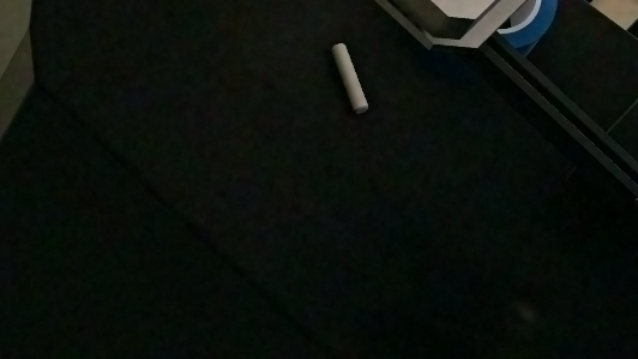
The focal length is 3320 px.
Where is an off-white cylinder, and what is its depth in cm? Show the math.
Location: (341, 53)
Endpoints: (336, 44), (362, 112)
Span in the image = √((362 − 336)² + (112 − 44)²) = 73 px
Actual span ≈ 4.9 cm
Distance from the camera = focal length × actual span ÷ span in the image = 3320 × 4.9 ÷ 73 = 222.8 cm
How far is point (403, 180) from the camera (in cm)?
216.7
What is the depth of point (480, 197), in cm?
218.2
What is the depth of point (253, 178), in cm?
212.5
